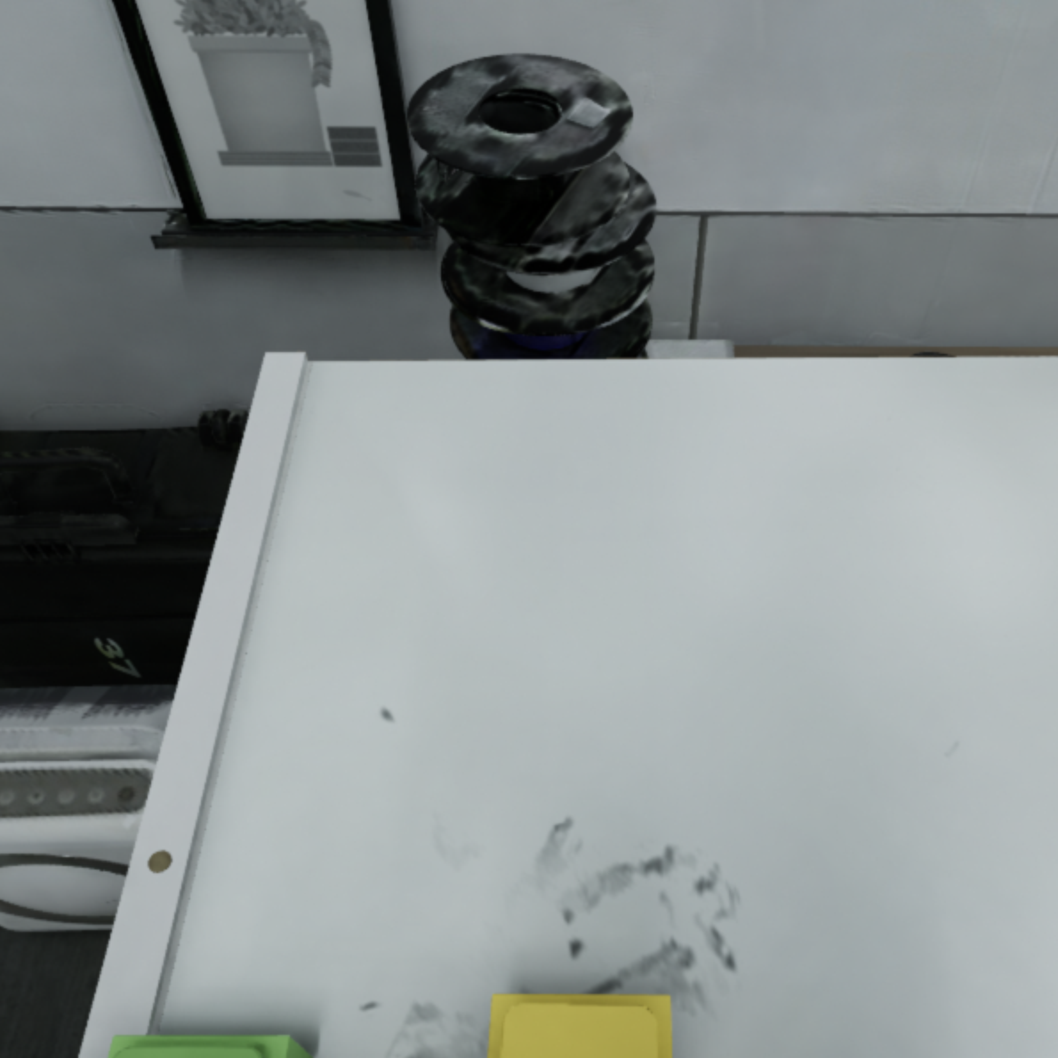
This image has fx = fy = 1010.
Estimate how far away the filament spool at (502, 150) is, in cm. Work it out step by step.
Physical size ~ 16.2 cm
Opposite edges: (423, 150), (614, 150)
Size in pixels = 614 - 423 = 191 px
Distance = focal length * physical size / size in pixels = 1010 * 16.2 / 191 = 85.7 cm
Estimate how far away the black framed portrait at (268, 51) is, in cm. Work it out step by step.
Physical size ~ 26.7 cm
Opposite edges: (137, 71), (396, 32)
Size in pixels = sqrt((396 - 137)**2 + (71 - 32)**2) = 262 px
Distance = focal length * physical size / size in pixels = 1010 * 26.7 / 262 = 102.9 cm
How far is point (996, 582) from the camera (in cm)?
26.6
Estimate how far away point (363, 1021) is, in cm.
20.2
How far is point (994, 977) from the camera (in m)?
0.208
